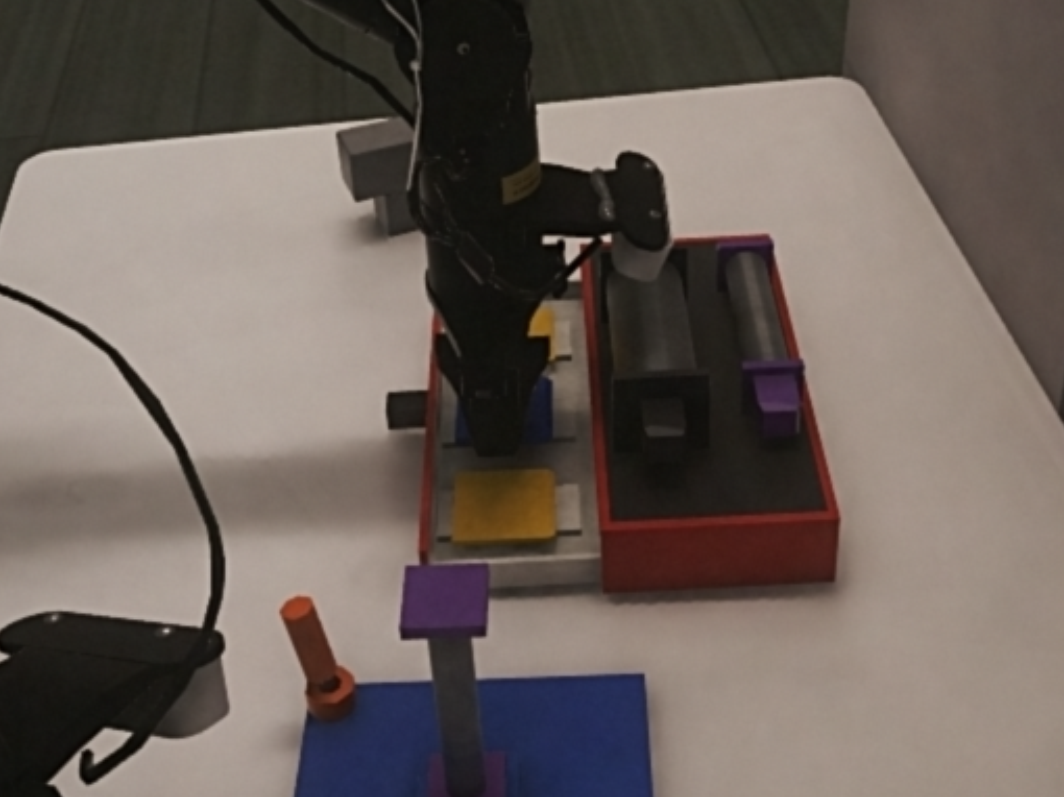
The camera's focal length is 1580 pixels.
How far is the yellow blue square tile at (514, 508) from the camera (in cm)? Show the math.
Physical size ≈ 5.0 cm
Opposite edges: (453, 508), (554, 508)
Size in the image = 554 − 453 = 101 px
Depth = focal length × physical size ÷ size in the image = 1580 × 5.0 ÷ 101 = 78.2 cm
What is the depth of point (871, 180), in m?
1.037
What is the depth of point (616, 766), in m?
0.648
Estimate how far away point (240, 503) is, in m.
0.804
